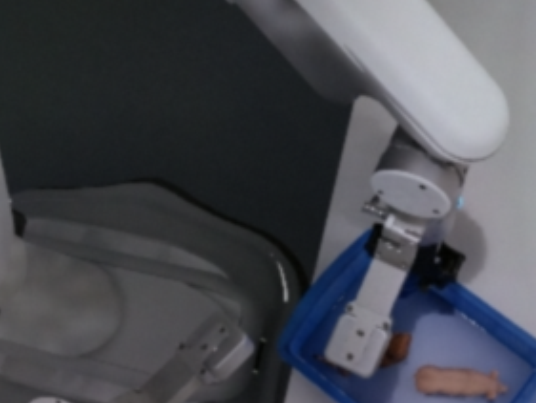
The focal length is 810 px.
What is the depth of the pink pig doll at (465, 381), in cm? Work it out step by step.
Actual span ≈ 9.9 cm
Opposite edges: (414, 377), (507, 386)
Apparent span = √((507 − 414)² + (386 − 377)²) = 93 px
Depth = focal length × actual span ÷ apparent span = 810 × 9.9 ÷ 93 = 86.2 cm
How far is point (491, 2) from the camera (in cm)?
99.1
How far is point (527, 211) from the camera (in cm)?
92.4
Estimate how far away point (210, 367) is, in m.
0.658
